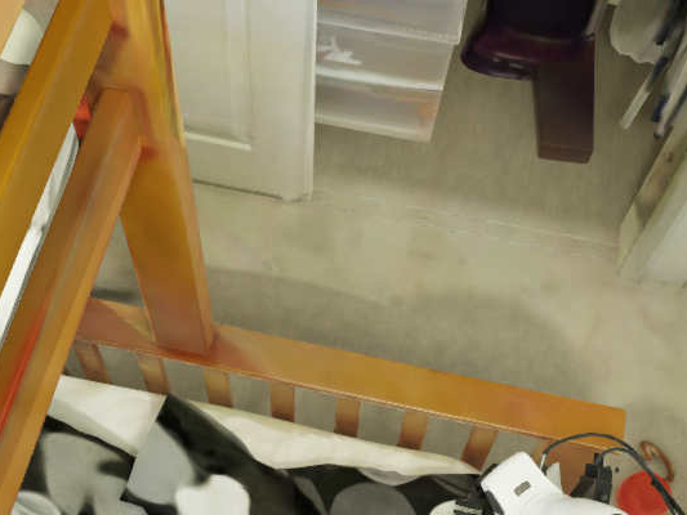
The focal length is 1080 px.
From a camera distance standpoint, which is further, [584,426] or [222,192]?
[222,192]

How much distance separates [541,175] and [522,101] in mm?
236

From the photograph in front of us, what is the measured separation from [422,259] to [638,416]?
0.62m

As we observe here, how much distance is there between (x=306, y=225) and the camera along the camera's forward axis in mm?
2647

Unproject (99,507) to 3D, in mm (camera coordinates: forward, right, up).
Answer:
(1424, -320, -330)

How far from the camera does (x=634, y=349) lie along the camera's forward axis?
8.274 ft

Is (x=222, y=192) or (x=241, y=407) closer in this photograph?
(x=241, y=407)

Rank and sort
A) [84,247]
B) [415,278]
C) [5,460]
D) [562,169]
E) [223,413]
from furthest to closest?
1. [562,169]
2. [415,278]
3. [223,413]
4. [84,247]
5. [5,460]

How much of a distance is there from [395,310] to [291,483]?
45.22 inches

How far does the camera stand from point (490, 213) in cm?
268.6

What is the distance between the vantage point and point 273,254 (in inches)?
102.59

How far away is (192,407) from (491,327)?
1195mm

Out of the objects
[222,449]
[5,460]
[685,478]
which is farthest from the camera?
[685,478]

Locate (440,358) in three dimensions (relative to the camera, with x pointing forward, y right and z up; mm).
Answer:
(2492, 223, -233)

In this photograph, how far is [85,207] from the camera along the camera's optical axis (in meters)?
0.91

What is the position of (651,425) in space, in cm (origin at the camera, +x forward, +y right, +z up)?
(243.3, 69.3, -37.8)

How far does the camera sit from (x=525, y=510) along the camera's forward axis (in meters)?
1.21

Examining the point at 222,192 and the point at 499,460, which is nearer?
the point at 499,460

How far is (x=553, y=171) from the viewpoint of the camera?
2752 mm

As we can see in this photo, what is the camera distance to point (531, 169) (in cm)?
275.4

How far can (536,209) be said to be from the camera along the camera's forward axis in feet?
8.85

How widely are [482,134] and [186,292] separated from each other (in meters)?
1.62

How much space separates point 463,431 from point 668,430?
0.46m
